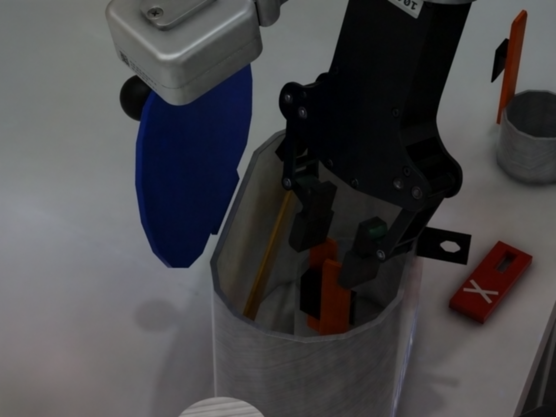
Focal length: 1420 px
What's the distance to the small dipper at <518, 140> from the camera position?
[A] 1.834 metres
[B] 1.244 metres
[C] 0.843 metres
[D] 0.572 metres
C
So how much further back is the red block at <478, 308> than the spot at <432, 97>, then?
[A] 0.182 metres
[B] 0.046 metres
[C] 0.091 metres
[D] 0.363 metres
A
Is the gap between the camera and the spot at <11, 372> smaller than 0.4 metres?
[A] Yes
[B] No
B
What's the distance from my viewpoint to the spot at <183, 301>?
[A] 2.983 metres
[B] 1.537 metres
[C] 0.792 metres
C
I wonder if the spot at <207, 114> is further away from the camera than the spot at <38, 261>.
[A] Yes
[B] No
B
